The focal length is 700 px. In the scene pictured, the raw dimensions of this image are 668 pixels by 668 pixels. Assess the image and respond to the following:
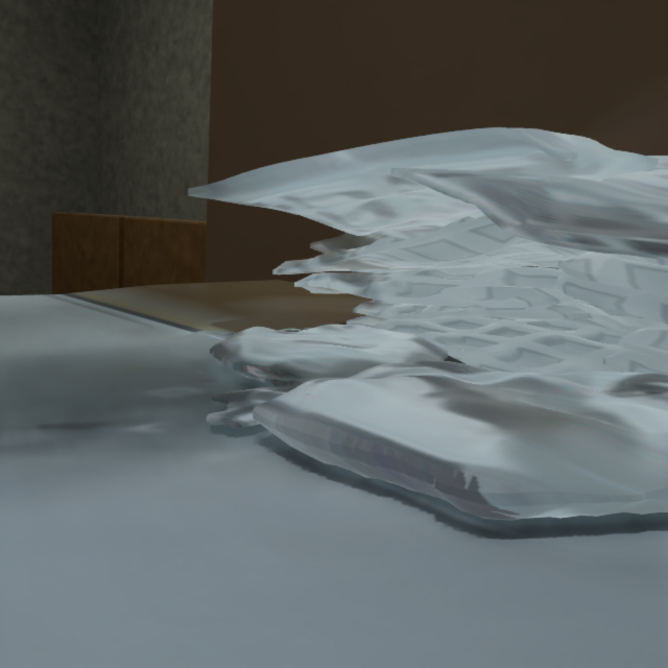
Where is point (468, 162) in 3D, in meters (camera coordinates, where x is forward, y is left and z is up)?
(0.214, -0.041, 0.052)

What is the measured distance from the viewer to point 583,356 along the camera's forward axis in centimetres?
30.7

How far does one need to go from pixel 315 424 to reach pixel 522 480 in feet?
0.18

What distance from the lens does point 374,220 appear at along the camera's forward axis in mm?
272

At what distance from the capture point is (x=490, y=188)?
18.8 cm

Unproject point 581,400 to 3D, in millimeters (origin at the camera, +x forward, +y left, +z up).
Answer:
(201, -71, -19)

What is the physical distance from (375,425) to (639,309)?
0.09 meters

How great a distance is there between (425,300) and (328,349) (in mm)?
42

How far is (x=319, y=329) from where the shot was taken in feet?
1.07

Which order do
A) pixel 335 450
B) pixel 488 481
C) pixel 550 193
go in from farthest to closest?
pixel 550 193 → pixel 335 450 → pixel 488 481

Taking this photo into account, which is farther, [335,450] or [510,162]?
[510,162]

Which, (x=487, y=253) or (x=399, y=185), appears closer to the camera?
(x=399, y=185)

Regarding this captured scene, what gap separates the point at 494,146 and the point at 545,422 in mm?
84

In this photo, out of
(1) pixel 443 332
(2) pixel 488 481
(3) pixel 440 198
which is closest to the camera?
(2) pixel 488 481

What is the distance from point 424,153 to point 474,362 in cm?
12.3

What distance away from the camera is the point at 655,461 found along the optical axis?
16.0cm

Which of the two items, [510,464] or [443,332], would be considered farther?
[443,332]

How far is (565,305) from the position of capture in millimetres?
281

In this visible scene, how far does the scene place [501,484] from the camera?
0.15m

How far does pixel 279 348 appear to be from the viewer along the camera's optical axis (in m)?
0.28

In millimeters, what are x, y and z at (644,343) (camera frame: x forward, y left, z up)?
(268, -118, -4)

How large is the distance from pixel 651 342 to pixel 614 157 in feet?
0.27

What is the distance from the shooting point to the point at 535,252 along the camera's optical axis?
1.082 ft
